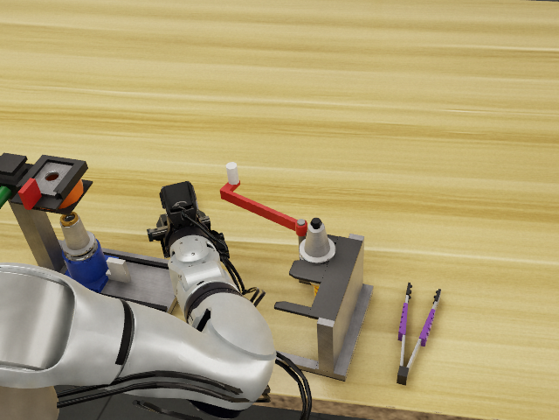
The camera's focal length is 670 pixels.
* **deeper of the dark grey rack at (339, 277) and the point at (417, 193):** The point at (417, 193)
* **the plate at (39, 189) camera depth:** 0.770 m
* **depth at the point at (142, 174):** 1.073 m
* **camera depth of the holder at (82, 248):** 0.855 m
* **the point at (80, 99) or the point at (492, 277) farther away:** The point at (80, 99)
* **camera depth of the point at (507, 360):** 0.782 m
